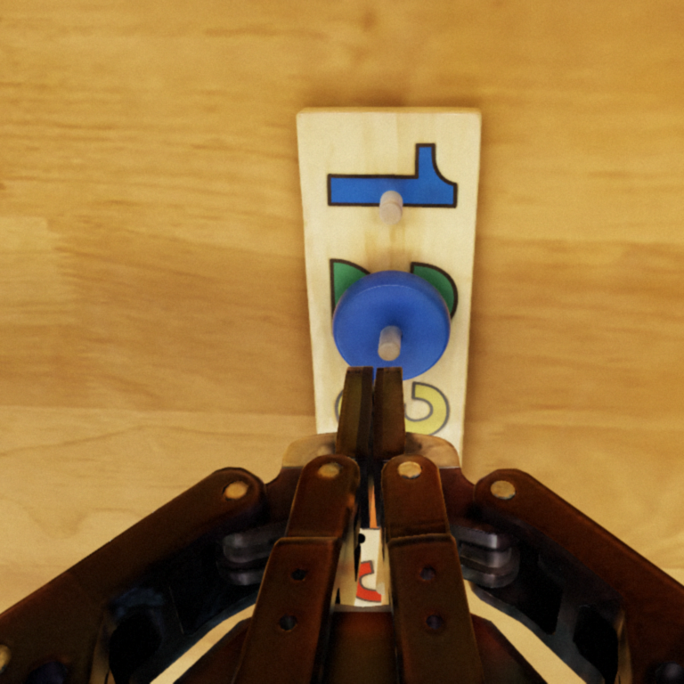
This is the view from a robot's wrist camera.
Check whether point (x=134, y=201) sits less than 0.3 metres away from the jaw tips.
yes
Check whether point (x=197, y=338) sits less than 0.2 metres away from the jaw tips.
yes
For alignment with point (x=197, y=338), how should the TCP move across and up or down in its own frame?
left: 0.066 metres and down: 0.018 metres
